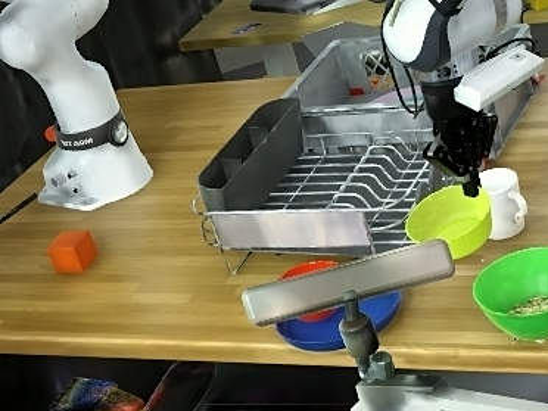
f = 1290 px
(1) Quick check: width of the cutlery holder at pixel x=271, y=155?
a. 0.11 m
b. 0.32 m
c. 0.06 m
d. 0.19 m
Solution: a
(2) Depth comparison between the yellow bowl at pixel x=435, y=214 and the dish rack at pixel x=388, y=128: which is farther?
a. the dish rack
b. the yellow bowl
Solution: a
(3) what depth is the cutlery holder at pixel x=271, y=155 at
a. 3.03 m
b. 1.42 m
c. 2.07 m
Solution: c
(4) How far off is the cutlery holder at pixel x=271, y=155 from the dish rack at pixel x=388, y=128?
a. 0.20 m
b. 0.39 m
Solution: a
